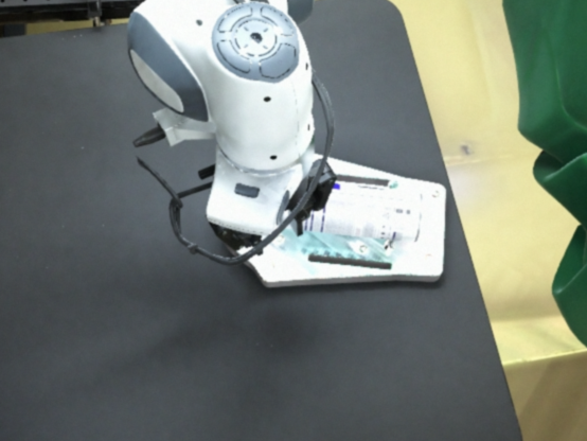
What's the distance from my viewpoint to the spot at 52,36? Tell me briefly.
That's 132.3 cm.
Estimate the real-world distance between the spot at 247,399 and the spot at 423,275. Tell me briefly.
Around 25.5 cm, point to point.
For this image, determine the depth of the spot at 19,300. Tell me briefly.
Maybe 116.1 cm.
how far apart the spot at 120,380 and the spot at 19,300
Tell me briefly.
Looks like 15.7 cm.
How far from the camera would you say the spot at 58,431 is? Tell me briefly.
Roughly 109.6 cm from the viewpoint.
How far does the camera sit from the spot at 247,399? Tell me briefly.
112.2 cm or so.
